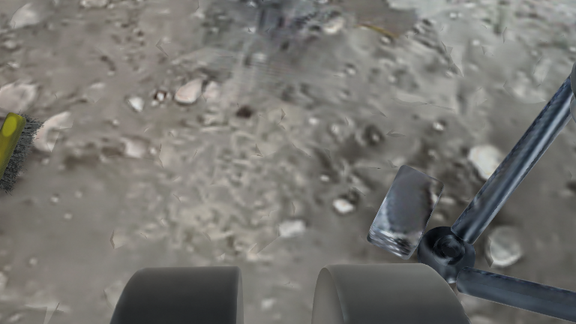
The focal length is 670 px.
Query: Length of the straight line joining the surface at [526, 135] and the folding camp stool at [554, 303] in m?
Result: 0.096m
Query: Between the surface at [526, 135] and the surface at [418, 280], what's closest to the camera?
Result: the surface at [418, 280]
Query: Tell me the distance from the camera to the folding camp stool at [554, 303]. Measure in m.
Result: 0.338m
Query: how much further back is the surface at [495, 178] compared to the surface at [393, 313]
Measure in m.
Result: 0.289m
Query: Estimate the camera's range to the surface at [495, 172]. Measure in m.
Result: 0.384m
